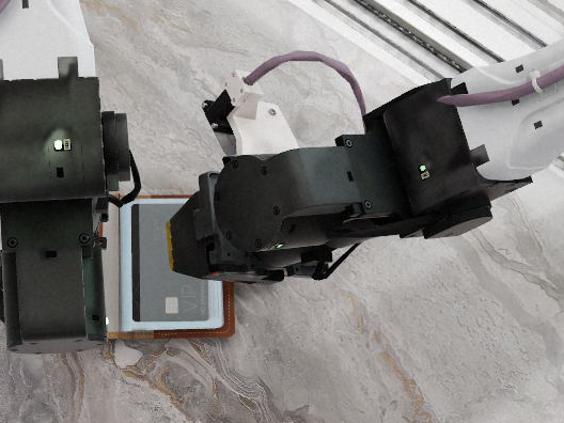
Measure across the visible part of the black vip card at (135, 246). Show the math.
Physical size ≈ 8.5 cm
Edges: (135, 204), (135, 321)
Size in the image = 321 - 204 = 117 px
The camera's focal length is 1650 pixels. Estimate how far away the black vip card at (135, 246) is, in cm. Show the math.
Depth = focal length × physical size / size in the image = 1650 × 8.5 / 117 = 119.9 cm
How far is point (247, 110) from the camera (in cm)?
108.6
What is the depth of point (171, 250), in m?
1.11
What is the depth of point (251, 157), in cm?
95.2
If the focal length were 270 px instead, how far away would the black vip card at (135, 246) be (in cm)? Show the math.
Depth = focal length × physical size / size in the image = 270 × 8.5 / 117 = 19.6 cm
